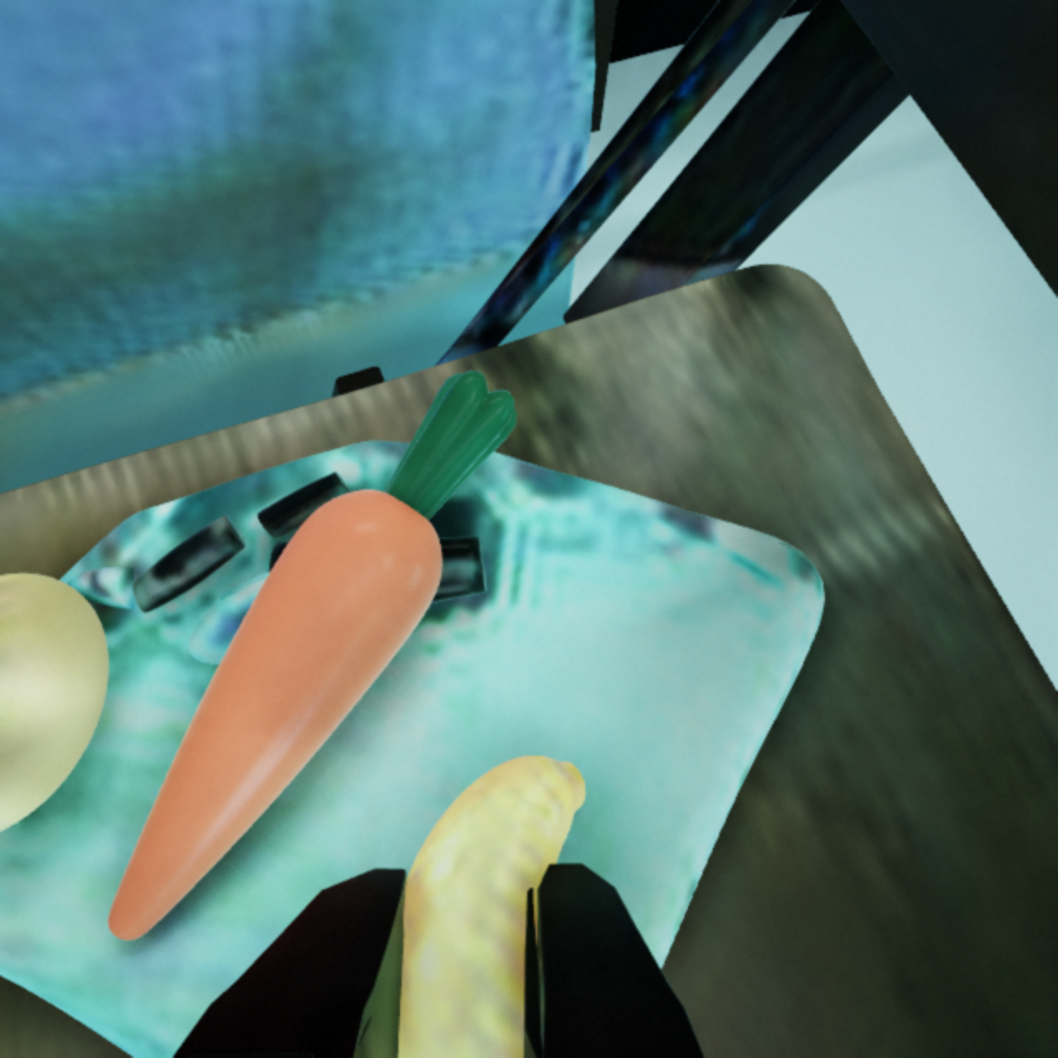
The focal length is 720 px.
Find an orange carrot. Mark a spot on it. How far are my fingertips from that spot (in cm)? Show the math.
Where the fingertips would meet: at (468, 934), depth ≈ 11.2 cm
Orange carrot: at (333, 612), depth ≈ 13.0 cm
Forward = object depth - fingertip depth = 13.0 - 11.2 = 1.8 cm
Right of the fingertips ≈ -2.6 cm
Down from the fingertips ≈ -4.8 cm
Distance = √(forward² + right² + down²) = √(1.8² + (-2.6)² + (-4.8)²) = 5.7 cm
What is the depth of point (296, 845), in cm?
14.4
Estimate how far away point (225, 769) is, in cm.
12.8
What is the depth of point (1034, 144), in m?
0.055
